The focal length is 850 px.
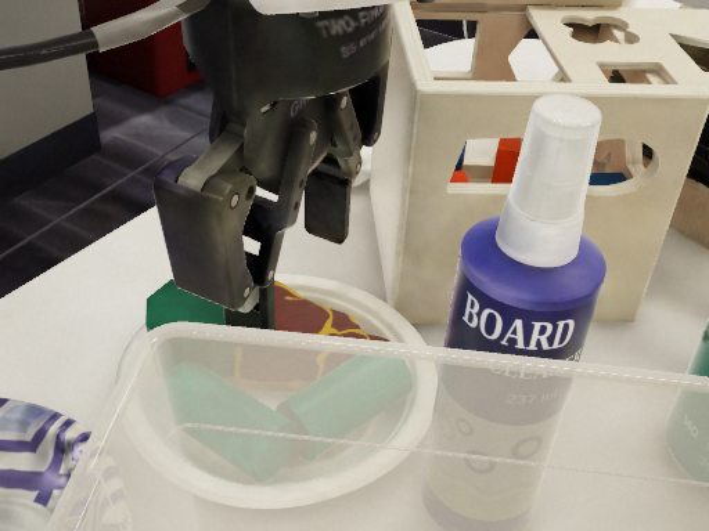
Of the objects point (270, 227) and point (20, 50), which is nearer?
point (20, 50)

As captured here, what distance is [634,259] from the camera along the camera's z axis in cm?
44.7

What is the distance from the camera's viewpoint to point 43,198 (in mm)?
1841

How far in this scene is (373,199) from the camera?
1.795 ft

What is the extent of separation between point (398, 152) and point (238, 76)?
167 mm

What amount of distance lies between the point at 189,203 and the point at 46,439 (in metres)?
0.139

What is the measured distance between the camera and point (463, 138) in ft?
1.295

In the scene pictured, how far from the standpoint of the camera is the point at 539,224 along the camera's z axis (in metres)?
0.272

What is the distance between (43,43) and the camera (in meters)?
0.218

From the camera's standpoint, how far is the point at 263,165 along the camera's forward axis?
299 millimetres

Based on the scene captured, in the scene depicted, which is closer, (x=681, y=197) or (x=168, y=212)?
(x=168, y=212)

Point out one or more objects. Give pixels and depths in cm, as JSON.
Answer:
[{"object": "white bottle cap", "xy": [554, 245], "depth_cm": 27.5}]

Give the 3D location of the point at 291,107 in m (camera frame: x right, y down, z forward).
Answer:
(-0.023, -0.057, 0.302)

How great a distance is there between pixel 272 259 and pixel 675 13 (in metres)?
0.313

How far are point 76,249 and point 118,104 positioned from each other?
0.622 metres

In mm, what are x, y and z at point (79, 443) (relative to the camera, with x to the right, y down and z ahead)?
(-111, 72, 341)

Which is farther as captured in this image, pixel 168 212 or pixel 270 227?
pixel 270 227

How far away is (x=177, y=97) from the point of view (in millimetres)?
2239
